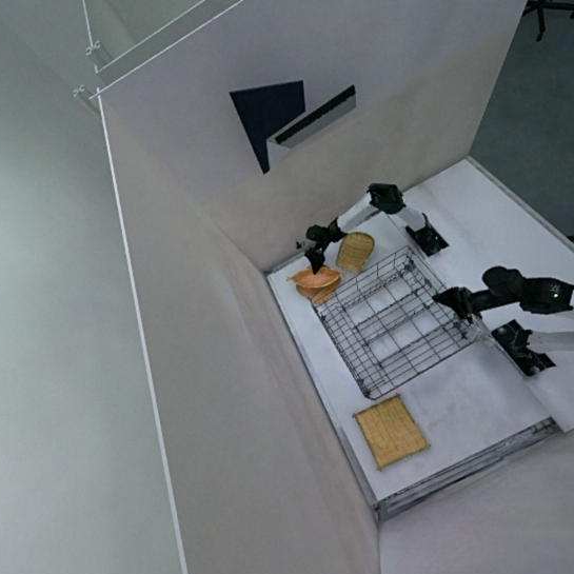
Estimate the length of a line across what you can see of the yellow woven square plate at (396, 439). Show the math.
True size: about 21.0 cm
Edges: (366, 443), (414, 420)
Apparent size = sqrt((414 - 366)^2 + (443 - 420)^2) = 53 px
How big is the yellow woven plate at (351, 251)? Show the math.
True size: about 21.5 cm
Edges: (349, 270), (361, 231)
Apparent size = sqrt((361 - 349)^2 + (270 - 231)^2) = 41 px
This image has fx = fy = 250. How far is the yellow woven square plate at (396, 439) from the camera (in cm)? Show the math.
Distance = focal length * true size / apparent size = 250 * 21.0 / 53 = 99.1 cm
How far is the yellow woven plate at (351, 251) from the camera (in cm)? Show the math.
Distance = focal length * true size / apparent size = 250 * 21.5 / 41 = 131.1 cm
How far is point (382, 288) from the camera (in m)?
1.176
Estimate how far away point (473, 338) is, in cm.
68.6
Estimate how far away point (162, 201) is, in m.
0.621
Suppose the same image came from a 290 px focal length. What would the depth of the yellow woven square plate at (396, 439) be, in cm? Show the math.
Distance = focal length * true size / apparent size = 290 * 21.0 / 53 = 114.9 cm
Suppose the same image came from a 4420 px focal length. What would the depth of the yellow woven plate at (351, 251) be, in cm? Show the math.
Distance = focal length * true size / apparent size = 4420 * 21.5 / 41 = 2317.8 cm
